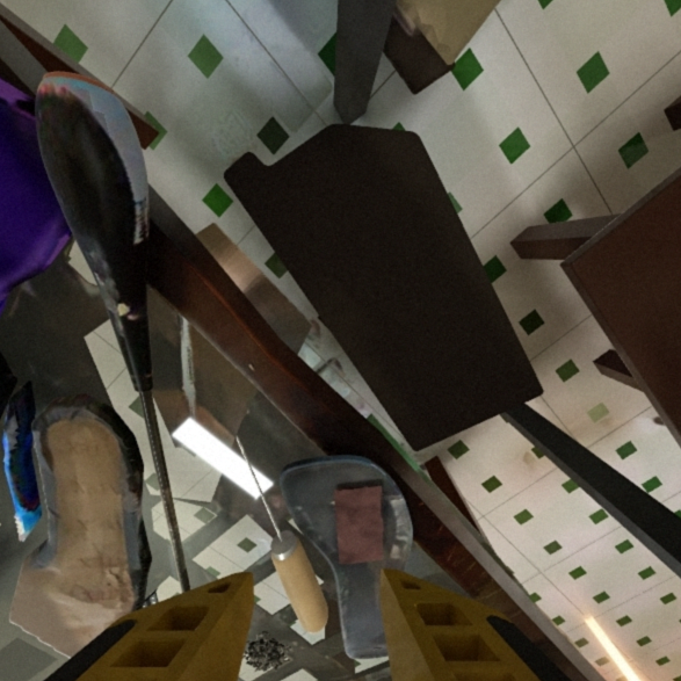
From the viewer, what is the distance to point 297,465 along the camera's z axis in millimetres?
160

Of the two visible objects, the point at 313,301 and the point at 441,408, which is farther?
the point at 441,408

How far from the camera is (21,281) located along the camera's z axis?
0.468 feet

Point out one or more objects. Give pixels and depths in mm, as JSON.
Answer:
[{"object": "awl", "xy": [310, 601], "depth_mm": 197}, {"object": "red brown sandpaper", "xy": [364, 509], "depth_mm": 182}, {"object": "narrow blue strip", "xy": [14, 424], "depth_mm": 158}, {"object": "long screwdriver", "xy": [95, 159], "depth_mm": 110}, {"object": "tan insole", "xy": [87, 595], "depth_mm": 195}, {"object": "dark stool", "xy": [424, 363], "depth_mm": 389}]

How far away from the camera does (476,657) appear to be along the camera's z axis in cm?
6.4

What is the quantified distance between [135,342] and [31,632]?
0.869 feet

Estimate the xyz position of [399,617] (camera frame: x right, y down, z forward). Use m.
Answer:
(0.015, 0.072, 0.073)

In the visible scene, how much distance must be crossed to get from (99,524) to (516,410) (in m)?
0.678

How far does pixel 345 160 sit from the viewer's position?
0.317 m

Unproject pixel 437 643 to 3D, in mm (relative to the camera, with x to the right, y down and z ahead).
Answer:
(22, 68, 63)

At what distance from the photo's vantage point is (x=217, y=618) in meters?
0.068

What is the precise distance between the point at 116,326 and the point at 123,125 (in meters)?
0.086

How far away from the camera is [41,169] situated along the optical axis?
121mm

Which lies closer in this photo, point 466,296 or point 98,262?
point 98,262

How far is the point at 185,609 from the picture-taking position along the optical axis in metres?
0.073

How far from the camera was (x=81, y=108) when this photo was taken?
4.17 inches

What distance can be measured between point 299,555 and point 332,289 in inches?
10.49

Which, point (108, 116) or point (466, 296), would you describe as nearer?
point (108, 116)
